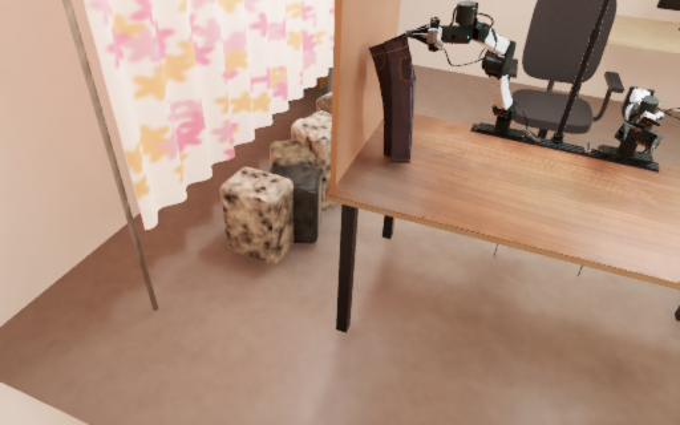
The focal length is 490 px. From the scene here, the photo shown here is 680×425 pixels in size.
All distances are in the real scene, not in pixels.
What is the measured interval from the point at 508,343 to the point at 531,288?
399mm

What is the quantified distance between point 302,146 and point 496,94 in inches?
43.36

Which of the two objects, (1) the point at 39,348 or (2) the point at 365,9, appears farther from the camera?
(1) the point at 39,348

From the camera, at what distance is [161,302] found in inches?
90.38

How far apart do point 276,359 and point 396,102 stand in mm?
1161

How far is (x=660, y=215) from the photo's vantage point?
5.659ft

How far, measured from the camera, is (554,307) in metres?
2.355

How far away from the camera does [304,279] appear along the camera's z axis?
8.019 feet

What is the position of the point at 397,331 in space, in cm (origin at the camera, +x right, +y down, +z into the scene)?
(26.1, 53.6, 220.8)

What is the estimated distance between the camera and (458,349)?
2.139 meters

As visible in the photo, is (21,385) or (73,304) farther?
(73,304)

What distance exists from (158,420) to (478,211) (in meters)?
1.409

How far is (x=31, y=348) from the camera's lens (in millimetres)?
2068

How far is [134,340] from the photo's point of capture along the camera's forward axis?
6.950ft

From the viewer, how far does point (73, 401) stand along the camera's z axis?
1.885 meters

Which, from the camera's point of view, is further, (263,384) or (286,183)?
(286,183)

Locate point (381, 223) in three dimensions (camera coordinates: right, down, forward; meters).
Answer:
(0.241, 0.065, 2.819)

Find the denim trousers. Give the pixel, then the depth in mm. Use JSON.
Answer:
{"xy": [397, 112], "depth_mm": 1753}
